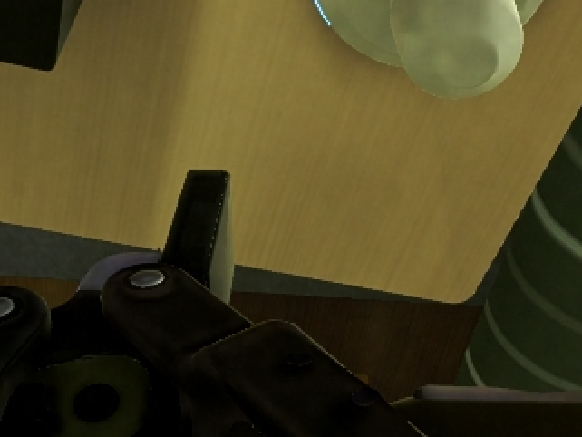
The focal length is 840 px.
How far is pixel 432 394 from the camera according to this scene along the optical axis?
98 millimetres

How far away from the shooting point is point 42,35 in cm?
36.0

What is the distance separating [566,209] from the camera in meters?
1.400

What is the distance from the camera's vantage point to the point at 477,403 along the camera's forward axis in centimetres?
9.5

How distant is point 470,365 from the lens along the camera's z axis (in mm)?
1779

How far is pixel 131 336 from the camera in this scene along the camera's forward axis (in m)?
0.106

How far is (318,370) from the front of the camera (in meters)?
0.087

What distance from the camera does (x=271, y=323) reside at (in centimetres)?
9.6

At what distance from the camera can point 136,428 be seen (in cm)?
11.5
